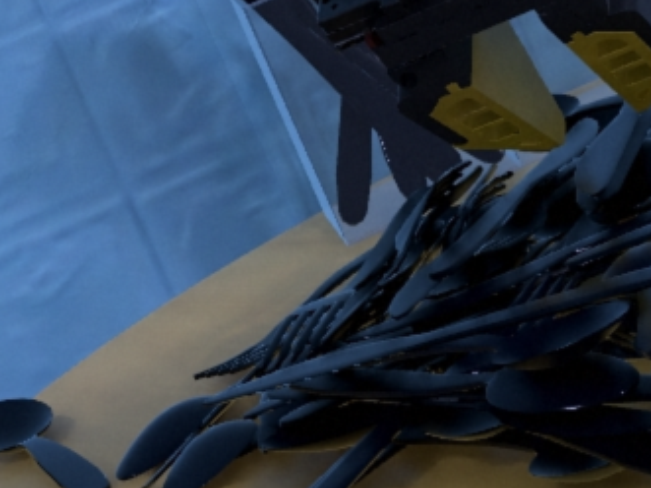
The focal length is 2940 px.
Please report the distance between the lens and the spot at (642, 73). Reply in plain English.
It's about 92.6 centimetres away.
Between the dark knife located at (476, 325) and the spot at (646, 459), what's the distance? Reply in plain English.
8.3 centimetres
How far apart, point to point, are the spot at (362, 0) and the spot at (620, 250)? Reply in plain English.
Somewhere around 10.8 centimetres.
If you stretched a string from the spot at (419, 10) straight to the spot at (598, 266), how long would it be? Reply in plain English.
They're about 9.8 centimetres apart.
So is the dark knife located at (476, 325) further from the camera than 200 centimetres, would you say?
No
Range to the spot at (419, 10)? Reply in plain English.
88.4 centimetres, roughly.
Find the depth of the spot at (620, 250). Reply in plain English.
About 88.1 centimetres from the camera.
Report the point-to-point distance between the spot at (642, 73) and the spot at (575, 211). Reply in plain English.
Best guess: 9.1 centimetres.
